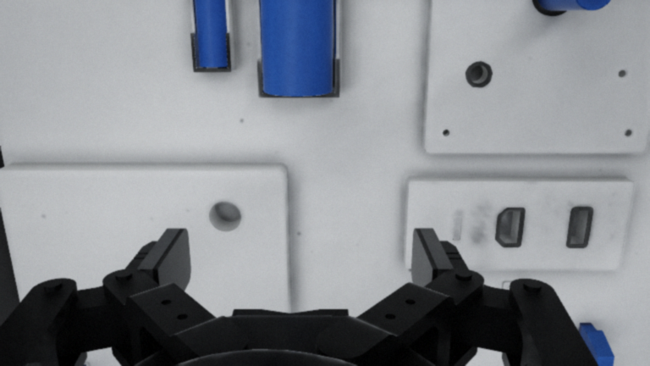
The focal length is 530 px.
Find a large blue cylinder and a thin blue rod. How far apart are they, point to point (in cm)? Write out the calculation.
Large blue cylinder: at (283, 32), depth ≈ 23.2 cm
Thin blue rod: at (215, 36), depth ≈ 25.0 cm
Offset across the image ≈ 3.3 cm
Depth offset = 25.0 − 23.2 = 1.8 cm
Straight-line distance = √(offset across the image² + depth offset²) = √(3.3² + 1.8²) = 3.8 cm
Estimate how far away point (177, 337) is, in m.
0.116
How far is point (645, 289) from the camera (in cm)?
30.2
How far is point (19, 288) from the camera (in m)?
0.295
